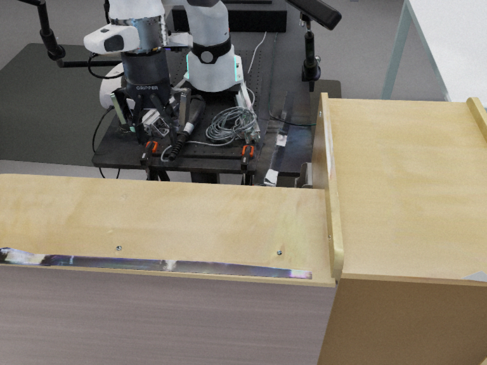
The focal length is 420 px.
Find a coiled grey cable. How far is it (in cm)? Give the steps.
Location: (251, 124)
Opposite edges: (205, 132), (254, 113)
Size in the image = √((254 - 205)² + (132 - 113)²) = 53 px
True size ≈ 14.9 cm
Distance = focal length × true size / size in the image = 420 × 14.9 / 53 = 118.1 cm
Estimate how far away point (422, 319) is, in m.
0.595
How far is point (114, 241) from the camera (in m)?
0.582
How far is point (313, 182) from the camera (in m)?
0.835
